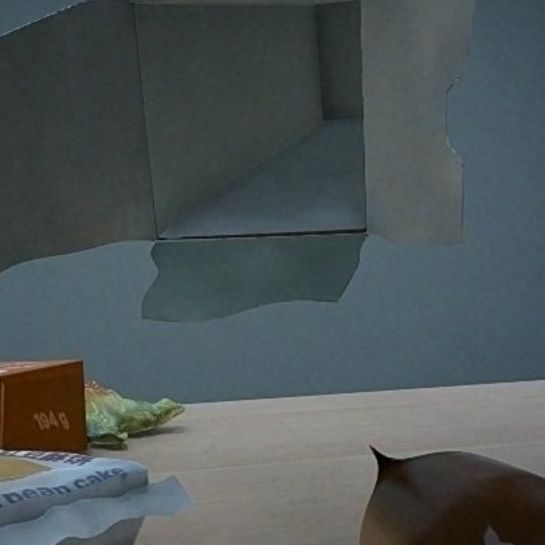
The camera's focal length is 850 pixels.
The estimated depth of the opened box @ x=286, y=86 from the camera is 31.6 cm.
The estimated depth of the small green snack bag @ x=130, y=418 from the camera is 52.0 cm.
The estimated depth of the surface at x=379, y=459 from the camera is 20.0 cm.
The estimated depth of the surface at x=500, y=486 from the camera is 15.7 cm.
